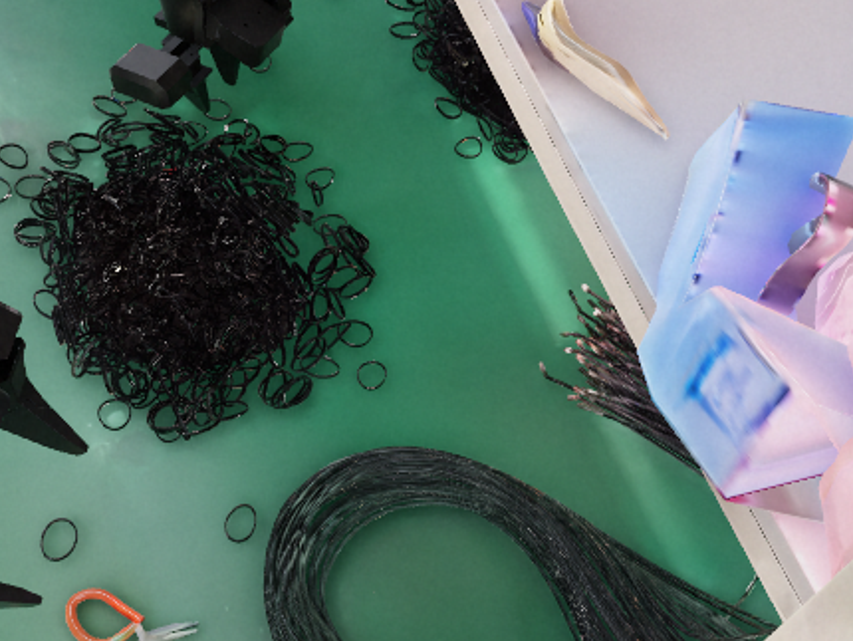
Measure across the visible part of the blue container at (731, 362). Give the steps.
Real size ~ 21.2 cm
Opposite edges: (744, 99), (757, 507)
Size in pixels = sqrt((757 - 744)**2 + (507 - 99)**2) = 408 px
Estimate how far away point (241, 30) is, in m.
1.102
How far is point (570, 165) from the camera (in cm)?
74.0
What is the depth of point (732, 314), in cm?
57.3
